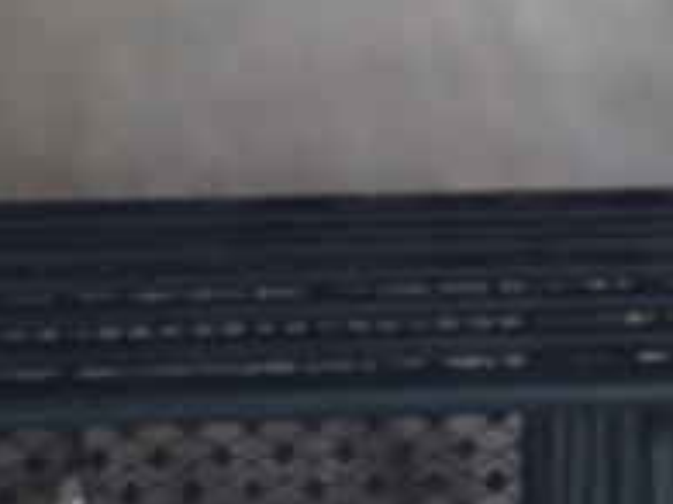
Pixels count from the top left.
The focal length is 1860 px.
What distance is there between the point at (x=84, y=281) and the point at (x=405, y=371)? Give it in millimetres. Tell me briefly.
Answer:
roughly 56 millimeters
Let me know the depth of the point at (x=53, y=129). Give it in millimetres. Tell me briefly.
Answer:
The point at (x=53, y=129) sits about 266 millimeters away.
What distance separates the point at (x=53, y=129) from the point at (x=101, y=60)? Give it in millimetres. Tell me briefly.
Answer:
Roughly 12 millimeters.
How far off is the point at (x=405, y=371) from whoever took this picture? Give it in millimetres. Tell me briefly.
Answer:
Around 145 millimeters.
